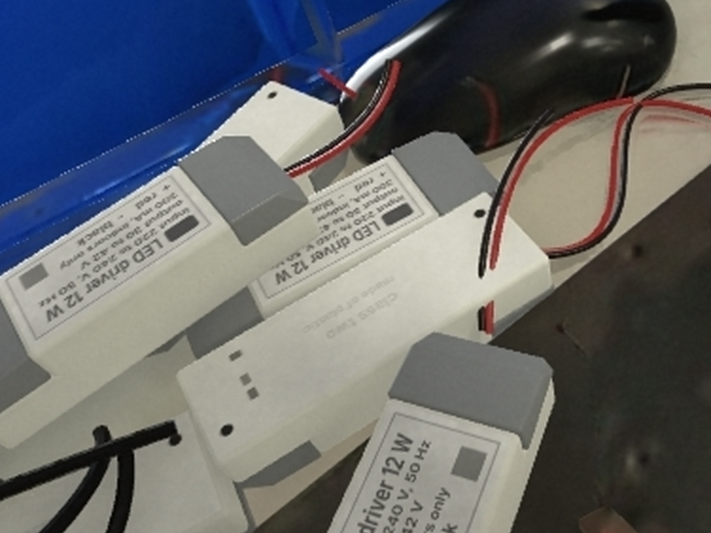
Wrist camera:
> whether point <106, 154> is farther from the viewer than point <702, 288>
yes
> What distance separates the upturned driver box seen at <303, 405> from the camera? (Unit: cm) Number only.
17.6
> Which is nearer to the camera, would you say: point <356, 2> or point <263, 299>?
point <263, 299>
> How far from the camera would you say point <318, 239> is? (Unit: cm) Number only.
20.6
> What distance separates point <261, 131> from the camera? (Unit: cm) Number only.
23.9
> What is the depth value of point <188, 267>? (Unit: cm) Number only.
18.8
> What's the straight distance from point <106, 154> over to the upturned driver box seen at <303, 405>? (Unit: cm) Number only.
13.2
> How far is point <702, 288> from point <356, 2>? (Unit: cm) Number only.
15.8
